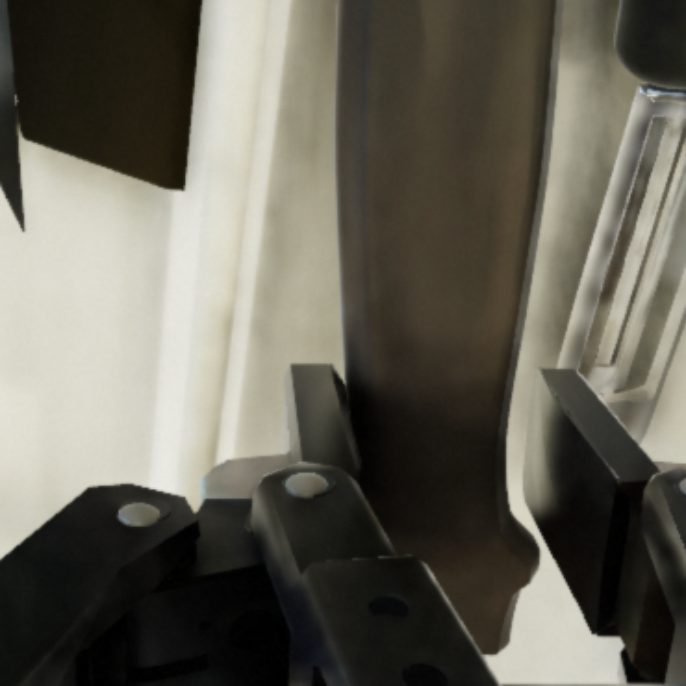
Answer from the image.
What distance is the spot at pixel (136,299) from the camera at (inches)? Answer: About 7.9 in
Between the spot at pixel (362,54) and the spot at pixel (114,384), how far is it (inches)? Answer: About 3.7 in
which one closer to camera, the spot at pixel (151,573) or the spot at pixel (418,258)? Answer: The spot at pixel (151,573)
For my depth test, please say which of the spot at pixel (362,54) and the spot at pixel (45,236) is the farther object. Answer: The spot at pixel (45,236)
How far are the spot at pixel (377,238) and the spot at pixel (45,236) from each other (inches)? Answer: About 2.8 in
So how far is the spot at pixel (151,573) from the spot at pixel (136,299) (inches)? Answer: About 3.8 in
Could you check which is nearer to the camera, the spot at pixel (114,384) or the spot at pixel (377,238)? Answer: The spot at pixel (377,238)
